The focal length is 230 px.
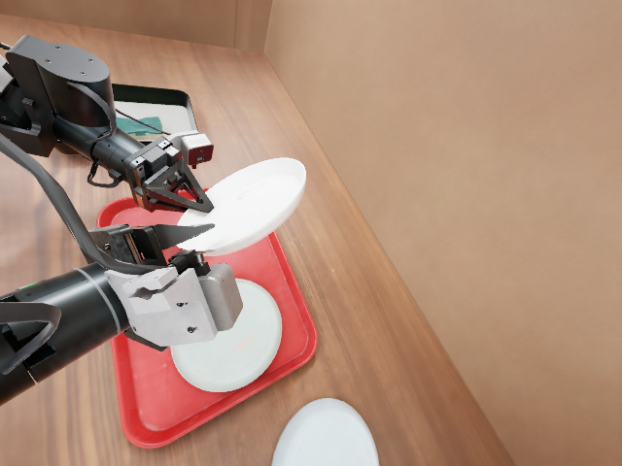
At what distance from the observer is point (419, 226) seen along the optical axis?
0.51 meters

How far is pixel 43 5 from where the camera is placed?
22.51 inches

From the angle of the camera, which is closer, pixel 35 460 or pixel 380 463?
pixel 35 460

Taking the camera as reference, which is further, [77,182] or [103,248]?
[77,182]

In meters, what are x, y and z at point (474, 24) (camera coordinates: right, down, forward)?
(0.257, -0.327, 0.353)

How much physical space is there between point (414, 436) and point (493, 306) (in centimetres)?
28.5

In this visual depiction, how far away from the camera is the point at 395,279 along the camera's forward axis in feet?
1.91

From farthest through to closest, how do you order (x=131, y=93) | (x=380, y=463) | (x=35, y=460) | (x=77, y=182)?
(x=131, y=93) → (x=77, y=182) → (x=380, y=463) → (x=35, y=460)

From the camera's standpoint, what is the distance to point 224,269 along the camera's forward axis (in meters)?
0.16

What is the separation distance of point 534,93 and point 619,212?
7.42 inches

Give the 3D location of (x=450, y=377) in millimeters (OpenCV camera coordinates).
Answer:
(312, 323, 504)

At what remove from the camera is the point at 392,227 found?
1.885 feet

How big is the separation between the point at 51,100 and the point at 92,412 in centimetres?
38.8

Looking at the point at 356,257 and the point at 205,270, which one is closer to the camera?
the point at 205,270

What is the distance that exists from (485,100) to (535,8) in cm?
10.8

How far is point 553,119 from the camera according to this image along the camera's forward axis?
1.014 ft

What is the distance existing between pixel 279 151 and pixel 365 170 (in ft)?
0.84

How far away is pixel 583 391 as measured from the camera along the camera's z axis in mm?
347

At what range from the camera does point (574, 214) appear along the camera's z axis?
0.31 metres

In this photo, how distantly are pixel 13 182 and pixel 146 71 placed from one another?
438mm

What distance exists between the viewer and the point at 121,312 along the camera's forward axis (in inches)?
6.23

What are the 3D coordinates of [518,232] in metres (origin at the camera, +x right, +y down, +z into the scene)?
(0.339, -0.001, 0.368)

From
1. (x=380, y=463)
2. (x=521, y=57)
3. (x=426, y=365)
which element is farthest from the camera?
(x=426, y=365)
